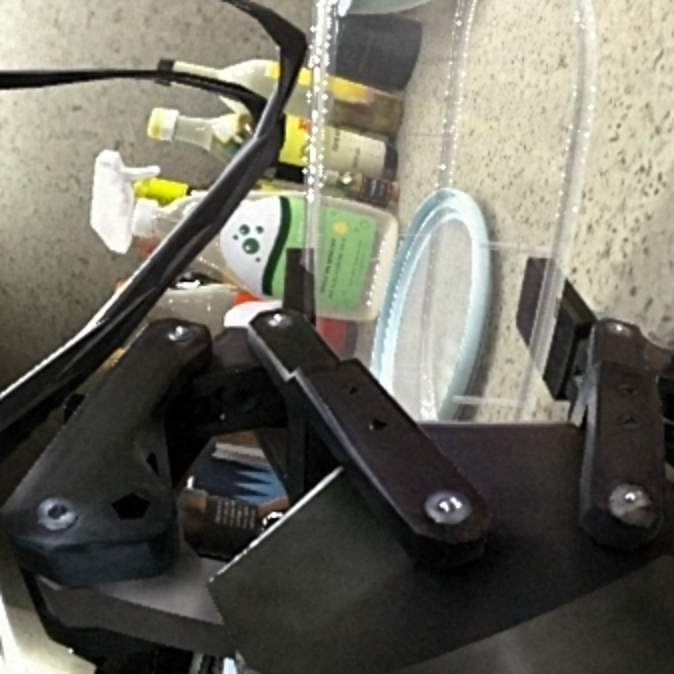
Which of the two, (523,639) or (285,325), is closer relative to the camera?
(523,639)

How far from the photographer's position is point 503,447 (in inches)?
3.87

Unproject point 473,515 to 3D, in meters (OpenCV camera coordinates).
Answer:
(0.017, 0.022, 0.076)

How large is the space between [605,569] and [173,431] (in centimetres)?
8.2

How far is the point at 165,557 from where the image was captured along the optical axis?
0.255 ft

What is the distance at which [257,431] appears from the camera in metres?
0.130

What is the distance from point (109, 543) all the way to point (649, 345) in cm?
11.6

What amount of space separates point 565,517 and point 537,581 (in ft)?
0.040

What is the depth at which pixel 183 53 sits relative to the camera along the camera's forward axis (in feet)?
2.253

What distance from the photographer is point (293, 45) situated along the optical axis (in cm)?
8.7

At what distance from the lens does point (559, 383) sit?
0.466 ft

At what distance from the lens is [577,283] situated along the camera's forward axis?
26.2cm

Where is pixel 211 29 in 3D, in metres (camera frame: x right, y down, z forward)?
(-0.146, -0.354, 0.673)

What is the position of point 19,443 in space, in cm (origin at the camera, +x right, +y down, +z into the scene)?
(-3.8, 1.3, 7.1)

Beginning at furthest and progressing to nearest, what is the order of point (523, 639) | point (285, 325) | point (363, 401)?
point (285, 325)
point (363, 401)
point (523, 639)

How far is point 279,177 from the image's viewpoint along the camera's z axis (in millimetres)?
610

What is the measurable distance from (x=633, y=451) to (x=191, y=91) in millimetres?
732

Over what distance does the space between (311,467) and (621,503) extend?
1.99 inches

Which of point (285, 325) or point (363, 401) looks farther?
point (285, 325)

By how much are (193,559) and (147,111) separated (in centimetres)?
74.0

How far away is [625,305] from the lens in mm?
224

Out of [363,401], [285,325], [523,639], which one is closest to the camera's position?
[523,639]
